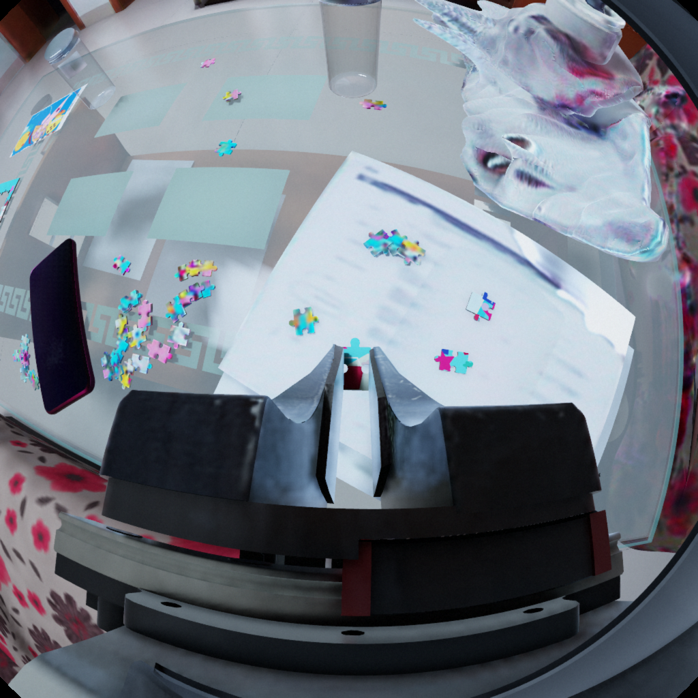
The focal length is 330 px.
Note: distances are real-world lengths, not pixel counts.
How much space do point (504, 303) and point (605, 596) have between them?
233 mm

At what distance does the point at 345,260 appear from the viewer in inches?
9.38

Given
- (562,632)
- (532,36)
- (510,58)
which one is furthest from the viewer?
(510,58)

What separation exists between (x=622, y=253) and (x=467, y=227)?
144 millimetres

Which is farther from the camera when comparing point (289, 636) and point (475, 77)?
point (475, 77)

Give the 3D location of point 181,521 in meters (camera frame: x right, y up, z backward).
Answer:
(-0.017, -0.018, -0.027)

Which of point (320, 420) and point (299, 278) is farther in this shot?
point (299, 278)

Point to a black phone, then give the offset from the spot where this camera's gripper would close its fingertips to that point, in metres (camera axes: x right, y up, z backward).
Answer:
[76,374], offset (-0.248, -0.025, -0.082)

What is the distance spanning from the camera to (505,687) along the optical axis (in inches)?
0.31

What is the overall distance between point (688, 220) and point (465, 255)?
55.3 centimetres

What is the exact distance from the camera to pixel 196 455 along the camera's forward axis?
31mm

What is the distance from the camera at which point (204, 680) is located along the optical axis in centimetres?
1.4

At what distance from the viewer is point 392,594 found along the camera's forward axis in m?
0.025

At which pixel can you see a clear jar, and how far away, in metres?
(356, 60), 0.211 metres

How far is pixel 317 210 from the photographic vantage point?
9.62 inches

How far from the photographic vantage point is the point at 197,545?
0.322 meters

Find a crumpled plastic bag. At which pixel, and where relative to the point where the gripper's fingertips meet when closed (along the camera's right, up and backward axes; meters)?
(517, 57), offset (0.149, 0.261, -0.042)

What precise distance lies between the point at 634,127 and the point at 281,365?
1.467ft

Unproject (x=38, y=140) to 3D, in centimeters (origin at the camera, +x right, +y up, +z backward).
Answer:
(-50.8, 34.2, -28.6)

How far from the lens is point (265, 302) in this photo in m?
0.236
